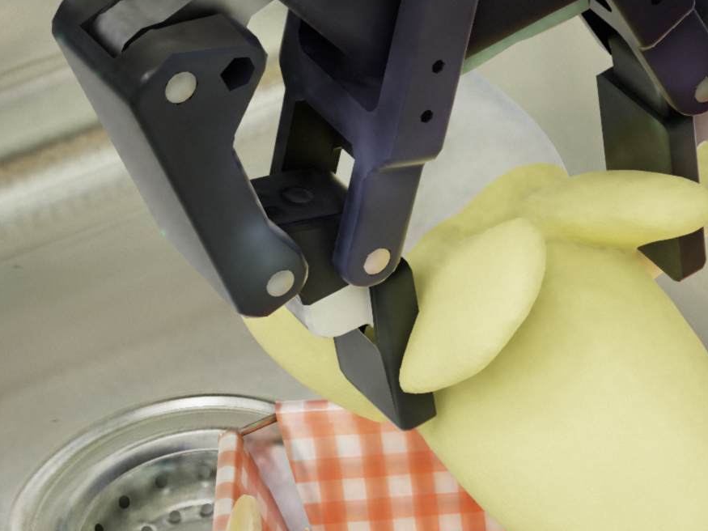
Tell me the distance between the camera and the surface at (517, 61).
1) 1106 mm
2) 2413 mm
1) 1106 mm

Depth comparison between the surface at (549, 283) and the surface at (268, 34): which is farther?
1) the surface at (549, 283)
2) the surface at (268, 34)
2) the surface at (268, 34)

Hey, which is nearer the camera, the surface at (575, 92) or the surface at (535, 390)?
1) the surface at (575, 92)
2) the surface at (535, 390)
2) the surface at (535, 390)

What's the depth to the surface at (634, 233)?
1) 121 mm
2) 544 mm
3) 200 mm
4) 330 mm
2) 544 mm

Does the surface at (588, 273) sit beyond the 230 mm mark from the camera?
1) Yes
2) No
1) Yes

